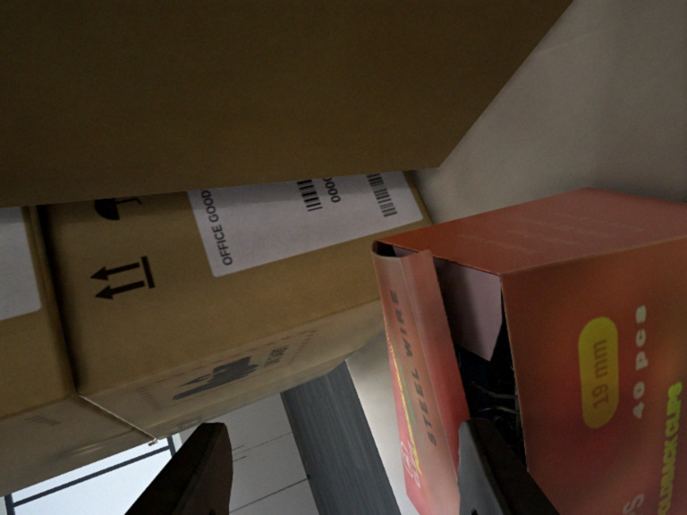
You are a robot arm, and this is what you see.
Which is farther from the spot the photo was taken from, the surface at (348,93) or the surface at (61,87)? Answer: The surface at (348,93).
Can you measure the surface at (112,57) to the surface at (447,349)? Answer: 11.0 centimeters.
How far off is the surface at (501,425) from whoever took this picture? Answer: 14.6 centimeters.
Which is closest to the camera between the surface at (524,310) and the surface at (112,57)? Answer: The surface at (524,310).
For this photo, is the surface at (151,256) or the surface at (447,349) closer to the camera? Answer: The surface at (447,349).
I'd like to know the distance between the surface at (61,87) and the surface at (524,310). Answer: 12.9 centimeters.
